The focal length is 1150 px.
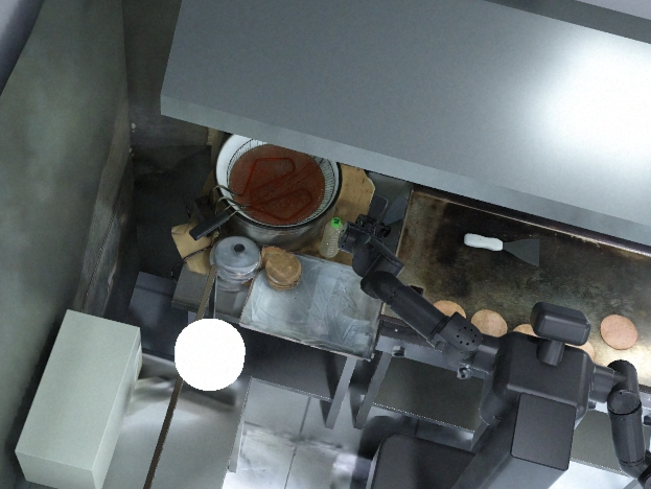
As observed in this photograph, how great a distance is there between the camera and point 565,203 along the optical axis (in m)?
2.687

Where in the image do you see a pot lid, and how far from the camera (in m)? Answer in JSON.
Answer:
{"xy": [237, 263], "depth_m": 3.675}

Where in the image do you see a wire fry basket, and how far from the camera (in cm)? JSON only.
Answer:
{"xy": [212, 220], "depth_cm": 360.5}

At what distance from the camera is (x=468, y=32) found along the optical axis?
2.630m

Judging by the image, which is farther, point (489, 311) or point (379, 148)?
point (489, 311)

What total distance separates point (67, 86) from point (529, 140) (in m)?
1.137

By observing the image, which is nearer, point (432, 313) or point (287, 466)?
point (432, 313)

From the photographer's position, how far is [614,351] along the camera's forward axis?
357.5cm

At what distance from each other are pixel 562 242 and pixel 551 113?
1160 millimetres

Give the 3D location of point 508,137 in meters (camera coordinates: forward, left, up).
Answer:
(2.668, -0.423, 0.248)

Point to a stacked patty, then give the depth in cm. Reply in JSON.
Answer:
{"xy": [280, 263], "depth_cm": 369.7}

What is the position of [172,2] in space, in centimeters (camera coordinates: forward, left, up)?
(321.3, 42.7, 67.7)

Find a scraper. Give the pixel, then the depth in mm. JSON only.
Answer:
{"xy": [532, 257], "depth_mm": 3701}

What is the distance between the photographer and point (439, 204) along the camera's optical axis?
3762mm

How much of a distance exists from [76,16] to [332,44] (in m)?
0.643

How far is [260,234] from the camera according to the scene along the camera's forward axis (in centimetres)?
370.2

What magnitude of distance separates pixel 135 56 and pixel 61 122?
67.0cm

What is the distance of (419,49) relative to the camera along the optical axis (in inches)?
104.14

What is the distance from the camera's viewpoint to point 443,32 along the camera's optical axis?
2634mm

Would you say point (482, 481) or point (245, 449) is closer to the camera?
point (482, 481)

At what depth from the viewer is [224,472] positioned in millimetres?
3420
